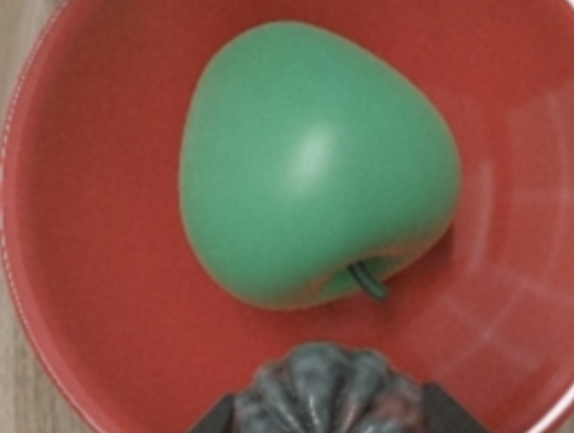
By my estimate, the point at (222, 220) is 11.9 cm from the camera.
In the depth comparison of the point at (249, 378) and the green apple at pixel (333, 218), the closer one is the green apple at pixel (333, 218).
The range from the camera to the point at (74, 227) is 15.2 cm.
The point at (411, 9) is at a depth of 16.1 cm.
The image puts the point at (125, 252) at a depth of 16.1 cm.
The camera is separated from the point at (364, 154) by 11.1 cm.
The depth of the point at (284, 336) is 16.8 cm.
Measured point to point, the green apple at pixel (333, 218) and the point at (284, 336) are 6.6 cm apart.
